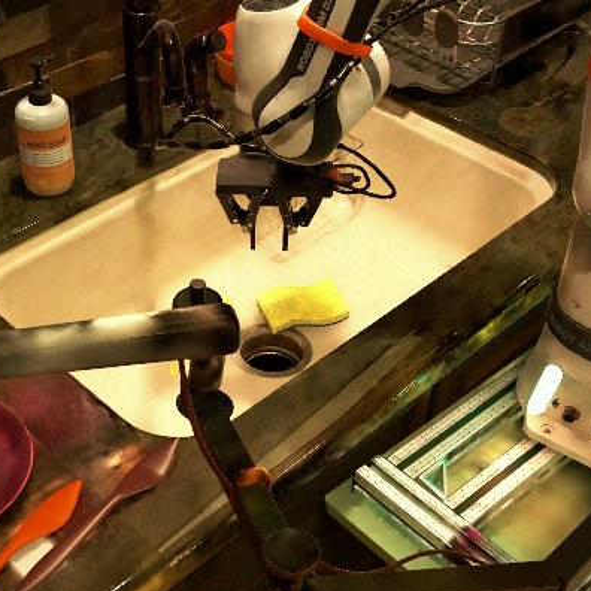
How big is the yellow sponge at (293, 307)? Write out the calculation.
Real size ≈ 12.0 cm
Endpoints: (261, 313), (343, 299)
Size in the image = √((343 - 261)² + (313 - 299)²) = 83 px
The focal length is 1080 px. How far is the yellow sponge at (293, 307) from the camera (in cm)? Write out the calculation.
Depth = focal length × real size / size in the image = 1080 × 12.0 / 83 = 156.1 cm
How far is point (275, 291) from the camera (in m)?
1.573
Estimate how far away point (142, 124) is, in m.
1.467
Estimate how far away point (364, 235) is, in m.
1.692
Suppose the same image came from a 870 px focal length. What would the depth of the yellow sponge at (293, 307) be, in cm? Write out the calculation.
Depth = focal length × real size / size in the image = 870 × 12.0 / 83 = 125.8 cm
